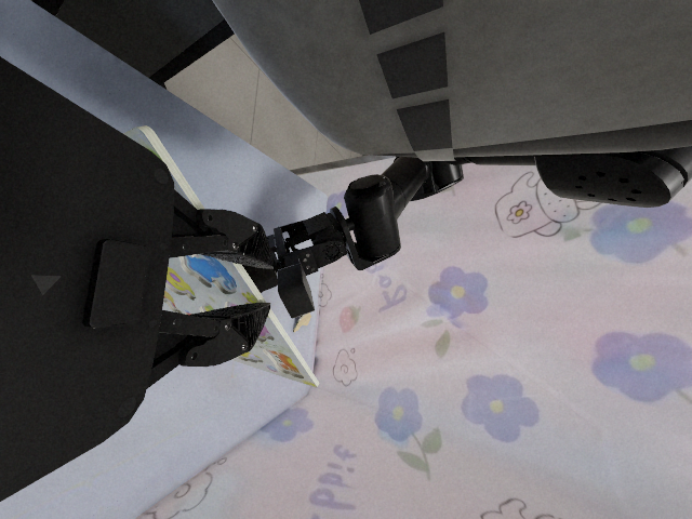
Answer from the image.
1. What is the distance between the camera and the spot at <425, 132>? (in centimeters) Leave out the unit.
12.3
2. How far away does the spot at <686, 361> sit from the point where this was shot? (in centimeters) Leave out the unit.
31.5
3. checking depth order, the spot at <20, 243> or the spot at <229, 111> nearer the camera?
spot at <20, 243>
4. Which has the lower depth value, the spot at <688, 457> or the spot at <148, 203>?
spot at <148, 203>
